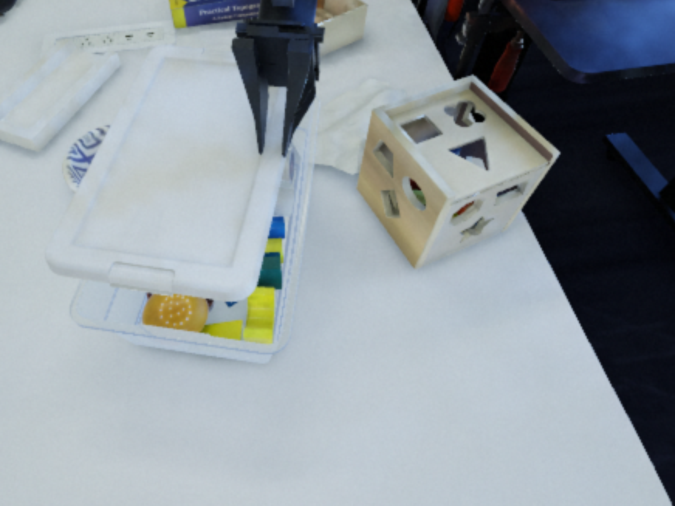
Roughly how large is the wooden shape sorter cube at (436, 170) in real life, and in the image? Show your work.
Real size ≈ 19.4 cm
Edges: (375, 214), (517, 114)
Size in pixels = √((517 - 375)² + (214 - 114)²) = 174 px
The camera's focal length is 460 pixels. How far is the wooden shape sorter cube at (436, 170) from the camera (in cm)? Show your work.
Distance from the camera = focal length · real size / size in pixels = 460 · 19.4 / 174 = 51.3 cm
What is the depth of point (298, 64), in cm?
41.9
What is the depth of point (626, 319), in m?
1.295
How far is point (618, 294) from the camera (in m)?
1.339
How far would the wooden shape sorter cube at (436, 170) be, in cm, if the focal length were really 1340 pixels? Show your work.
Distance from the camera = focal length · real size / size in pixels = 1340 · 19.4 / 174 = 149.4 cm
